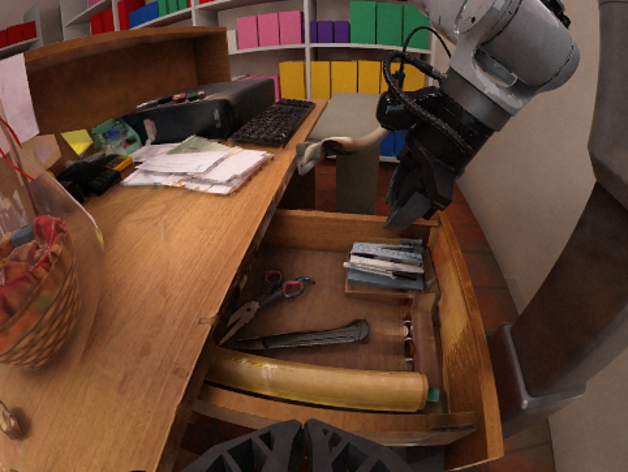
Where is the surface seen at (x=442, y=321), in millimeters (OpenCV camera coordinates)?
(180, 120, 349)

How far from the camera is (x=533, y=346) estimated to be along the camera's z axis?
0.209 metres

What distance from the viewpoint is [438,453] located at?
36.2 cm

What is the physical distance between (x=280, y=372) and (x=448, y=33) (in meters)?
0.393

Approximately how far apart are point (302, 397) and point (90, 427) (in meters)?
0.209

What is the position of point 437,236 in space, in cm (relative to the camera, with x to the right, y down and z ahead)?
(20.0, 0.1, 42.3)

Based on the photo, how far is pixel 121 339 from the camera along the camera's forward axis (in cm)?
21.2

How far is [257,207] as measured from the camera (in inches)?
15.00

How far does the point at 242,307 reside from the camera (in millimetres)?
381

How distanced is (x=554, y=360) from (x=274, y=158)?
53.0 cm

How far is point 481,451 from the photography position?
160 millimetres

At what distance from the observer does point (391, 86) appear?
0.627 ft

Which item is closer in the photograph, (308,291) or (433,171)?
(433,171)

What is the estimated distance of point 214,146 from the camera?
550 millimetres

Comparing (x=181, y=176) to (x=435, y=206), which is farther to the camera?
(x=181, y=176)

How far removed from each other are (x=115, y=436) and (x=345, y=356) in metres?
0.270

